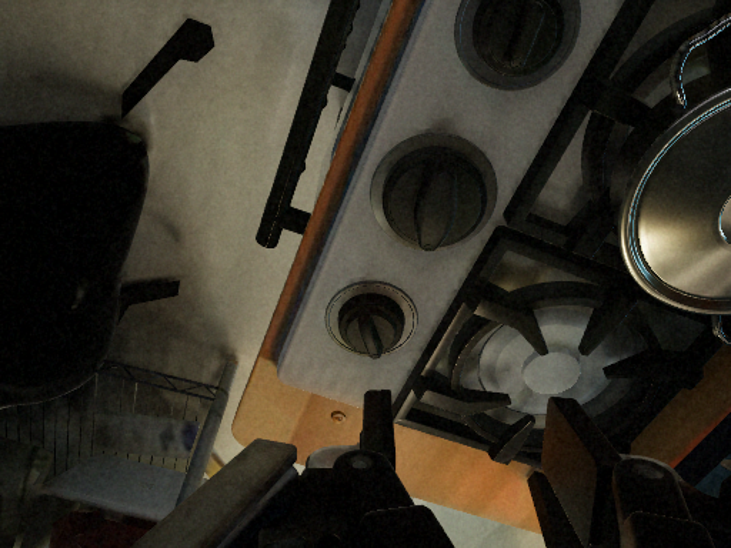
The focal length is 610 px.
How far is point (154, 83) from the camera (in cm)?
85.3
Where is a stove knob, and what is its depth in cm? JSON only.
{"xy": [376, 313], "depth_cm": 31.0}
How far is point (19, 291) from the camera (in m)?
0.84
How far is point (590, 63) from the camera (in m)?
0.25
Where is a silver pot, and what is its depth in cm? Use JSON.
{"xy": [681, 96], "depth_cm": 20.8}
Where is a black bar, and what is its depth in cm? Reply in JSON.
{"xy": [283, 213], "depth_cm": 38.2}
